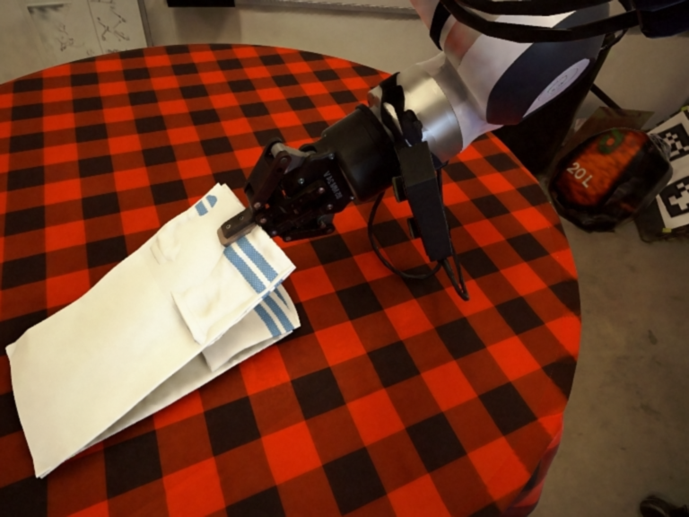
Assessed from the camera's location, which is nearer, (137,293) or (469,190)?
(137,293)

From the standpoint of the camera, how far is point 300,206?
0.391 meters

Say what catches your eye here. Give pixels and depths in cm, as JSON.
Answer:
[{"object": "white towel", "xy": [207, 297], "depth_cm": 37.6}]

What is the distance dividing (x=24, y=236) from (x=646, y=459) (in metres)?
1.449

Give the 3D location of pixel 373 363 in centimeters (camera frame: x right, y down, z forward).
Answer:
(2.9, 10.4, 42.7)

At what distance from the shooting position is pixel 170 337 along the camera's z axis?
1.204 ft

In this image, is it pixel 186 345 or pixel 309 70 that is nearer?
pixel 186 345

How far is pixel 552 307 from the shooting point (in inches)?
19.48

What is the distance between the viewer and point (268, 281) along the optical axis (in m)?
0.362

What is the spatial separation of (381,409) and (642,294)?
1.517 metres

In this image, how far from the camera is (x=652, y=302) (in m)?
1.500

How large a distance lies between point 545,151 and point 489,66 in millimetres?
1641

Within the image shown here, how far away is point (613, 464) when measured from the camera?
1121 mm

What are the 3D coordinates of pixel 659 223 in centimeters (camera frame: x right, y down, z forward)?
(128.1, -14.4, 173.9)

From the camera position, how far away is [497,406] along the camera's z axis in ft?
1.346

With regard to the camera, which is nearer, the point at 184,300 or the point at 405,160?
the point at 405,160

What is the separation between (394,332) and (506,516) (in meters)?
0.233

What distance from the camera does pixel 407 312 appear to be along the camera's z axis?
0.470 meters
